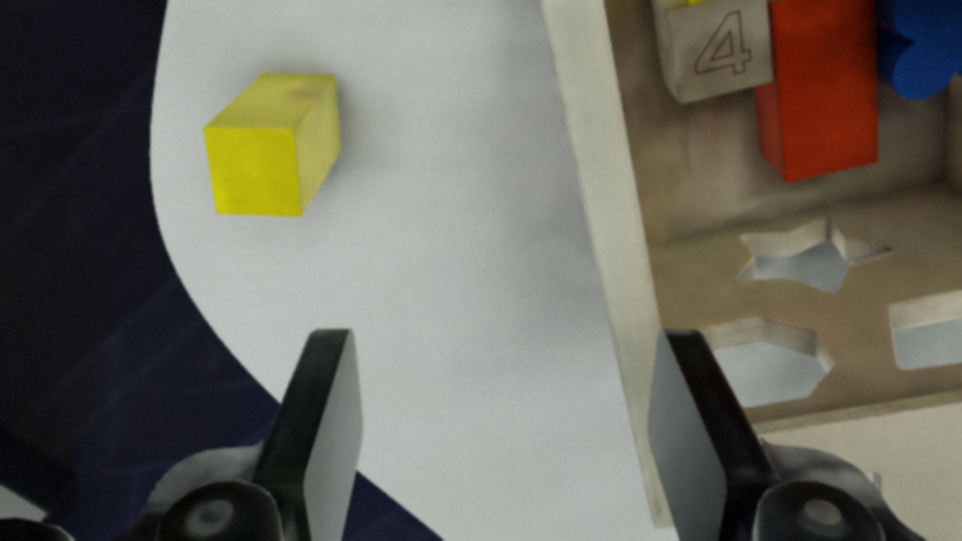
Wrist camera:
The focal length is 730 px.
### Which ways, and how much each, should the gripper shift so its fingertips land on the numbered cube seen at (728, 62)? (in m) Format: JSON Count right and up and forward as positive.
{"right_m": 0.071, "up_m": 0.030, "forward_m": 0.124}

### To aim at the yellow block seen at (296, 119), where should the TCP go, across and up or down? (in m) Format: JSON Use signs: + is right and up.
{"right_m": -0.061, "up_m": 0.014}

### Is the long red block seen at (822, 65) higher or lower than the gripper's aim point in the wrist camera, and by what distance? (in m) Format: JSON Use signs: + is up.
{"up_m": 0.030}

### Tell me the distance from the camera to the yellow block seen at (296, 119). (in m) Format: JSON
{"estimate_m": 0.227}

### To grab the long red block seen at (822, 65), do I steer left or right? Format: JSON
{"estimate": "right"}

